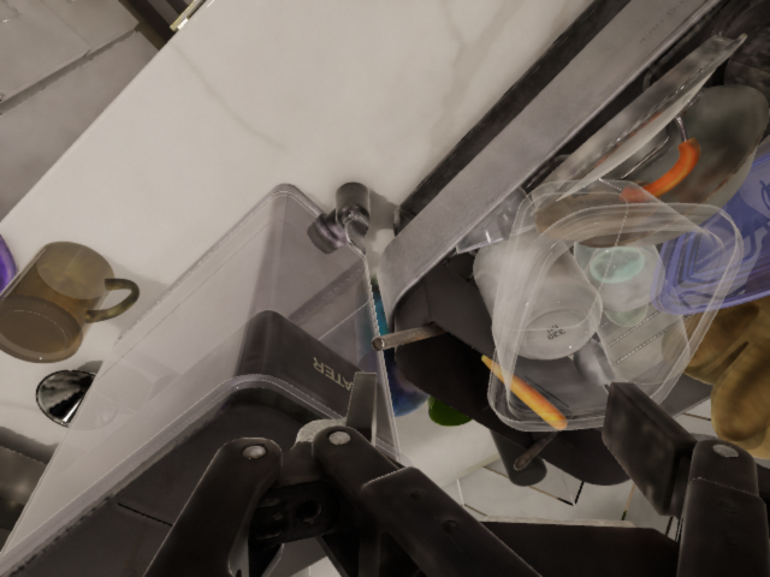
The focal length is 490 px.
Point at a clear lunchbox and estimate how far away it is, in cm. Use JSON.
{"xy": [658, 329], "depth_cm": 29.0}
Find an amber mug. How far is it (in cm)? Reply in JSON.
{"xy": [51, 279], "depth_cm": 39.7}
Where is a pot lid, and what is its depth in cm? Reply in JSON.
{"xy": [604, 143], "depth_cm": 26.1}
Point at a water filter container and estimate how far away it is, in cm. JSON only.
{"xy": [306, 337], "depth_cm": 28.6}
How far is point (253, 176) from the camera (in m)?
0.419
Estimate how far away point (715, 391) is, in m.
0.414
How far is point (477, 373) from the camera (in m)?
0.422
